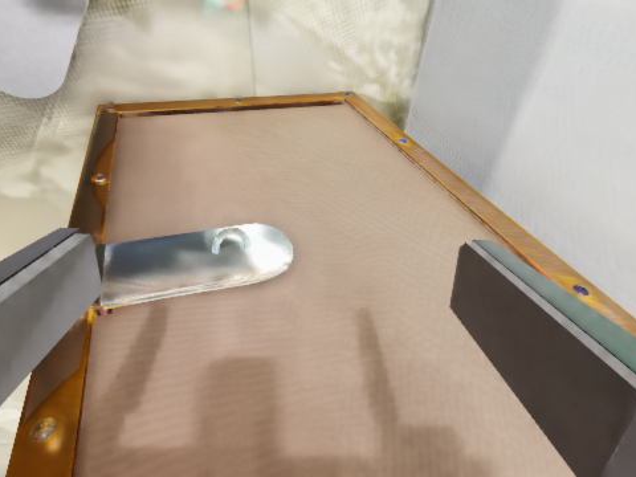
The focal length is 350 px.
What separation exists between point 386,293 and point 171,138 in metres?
0.202

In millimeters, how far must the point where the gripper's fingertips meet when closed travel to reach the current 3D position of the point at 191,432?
73

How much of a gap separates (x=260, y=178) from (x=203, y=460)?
16.7cm

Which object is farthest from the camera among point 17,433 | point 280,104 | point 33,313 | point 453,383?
point 280,104

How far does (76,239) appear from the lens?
0.066 m

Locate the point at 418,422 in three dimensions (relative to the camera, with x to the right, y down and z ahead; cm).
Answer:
(3.4, 6.3, 12.3)

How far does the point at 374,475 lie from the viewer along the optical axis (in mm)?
109

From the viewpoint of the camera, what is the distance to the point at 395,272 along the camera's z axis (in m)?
0.178

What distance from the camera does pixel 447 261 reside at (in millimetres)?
188

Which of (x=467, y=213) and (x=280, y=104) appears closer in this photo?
(x=467, y=213)

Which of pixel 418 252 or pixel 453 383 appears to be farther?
pixel 418 252

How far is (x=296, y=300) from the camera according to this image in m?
0.157

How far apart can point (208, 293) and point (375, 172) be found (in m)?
0.150

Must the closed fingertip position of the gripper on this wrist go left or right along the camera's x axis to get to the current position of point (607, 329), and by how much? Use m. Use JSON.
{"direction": "right", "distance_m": 0.048}

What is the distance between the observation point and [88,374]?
0.120 meters

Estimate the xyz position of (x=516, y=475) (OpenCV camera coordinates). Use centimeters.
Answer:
(6.1, 7.4, 11.5)

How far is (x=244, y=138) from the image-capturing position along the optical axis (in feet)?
0.901

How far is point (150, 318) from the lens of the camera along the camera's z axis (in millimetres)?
141

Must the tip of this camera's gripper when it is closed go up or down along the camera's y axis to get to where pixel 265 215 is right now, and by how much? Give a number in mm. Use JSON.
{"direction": "up", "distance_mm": 20}

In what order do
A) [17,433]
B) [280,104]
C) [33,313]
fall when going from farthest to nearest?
[280,104]
[17,433]
[33,313]

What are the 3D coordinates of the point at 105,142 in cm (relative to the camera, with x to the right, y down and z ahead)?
(-15.5, -7.0, 24.4)

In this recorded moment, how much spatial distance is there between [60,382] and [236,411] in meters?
0.062

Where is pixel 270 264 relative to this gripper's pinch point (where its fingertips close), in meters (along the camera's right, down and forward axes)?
(-0.014, 0.006, 0.088)

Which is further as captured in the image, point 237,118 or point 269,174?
point 237,118

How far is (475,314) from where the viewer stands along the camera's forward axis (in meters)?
0.072

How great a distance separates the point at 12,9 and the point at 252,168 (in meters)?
0.188

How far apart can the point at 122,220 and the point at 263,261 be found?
0.281 ft
